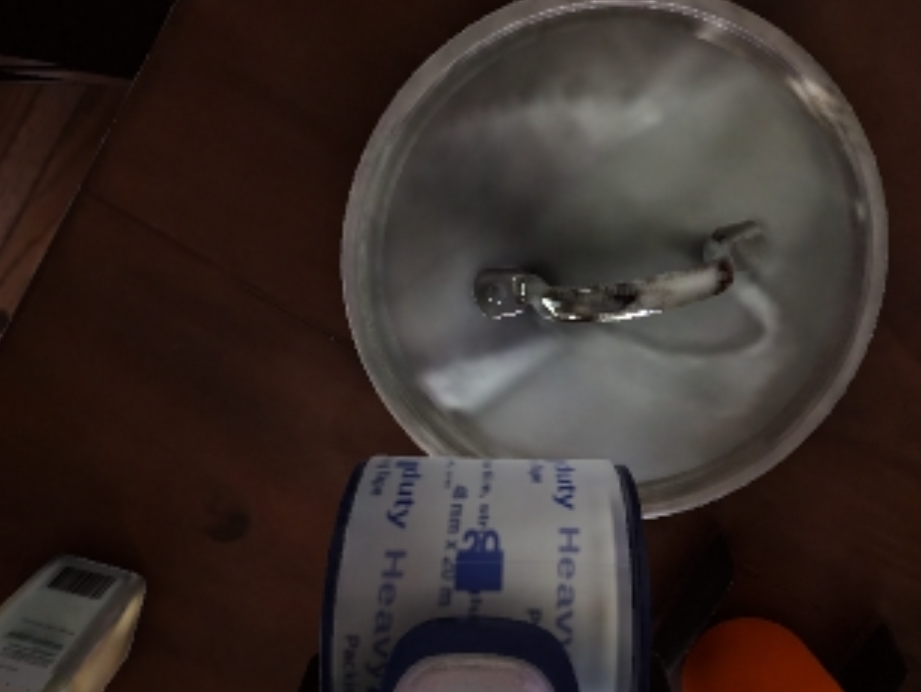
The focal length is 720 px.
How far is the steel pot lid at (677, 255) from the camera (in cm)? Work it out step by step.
Actual span ≈ 19.1 cm
Endpoints: (360, 163), (878, 314)
Span in pixels = √((878 - 360)² + (314 - 163)²) = 540 px
Depth = focal length · actual span / span in pixels = 720 · 19.1 / 540 = 25.5 cm
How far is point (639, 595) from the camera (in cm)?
12.0
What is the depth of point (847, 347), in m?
0.261
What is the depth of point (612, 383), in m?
0.258
